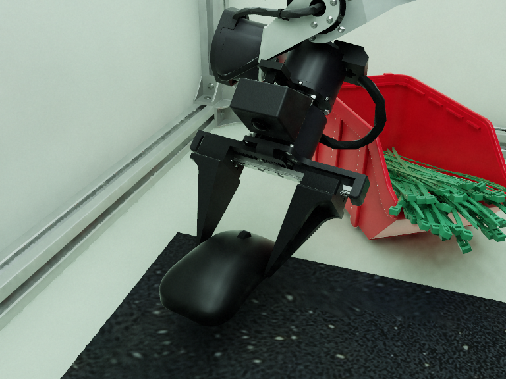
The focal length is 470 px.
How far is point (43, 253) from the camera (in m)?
0.46
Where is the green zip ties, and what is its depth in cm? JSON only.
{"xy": [433, 229], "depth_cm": 40.1}
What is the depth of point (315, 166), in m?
0.39
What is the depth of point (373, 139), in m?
0.45
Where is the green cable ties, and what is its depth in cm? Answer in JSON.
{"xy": [408, 197], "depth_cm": 43.3}
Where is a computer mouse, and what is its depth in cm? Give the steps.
Position in the image: (232, 254)
Endpoints: (191, 250), (247, 298)
Apparent size = sqrt((247 - 191)**2 + (298 - 250)**2) = 74 px
Real size ~ 5.8 cm
Distance from the camera = focal length * real size / apparent size = 470 * 5.8 / 74 = 36.8 cm
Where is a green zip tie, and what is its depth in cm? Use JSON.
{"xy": [467, 185], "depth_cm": 43.9}
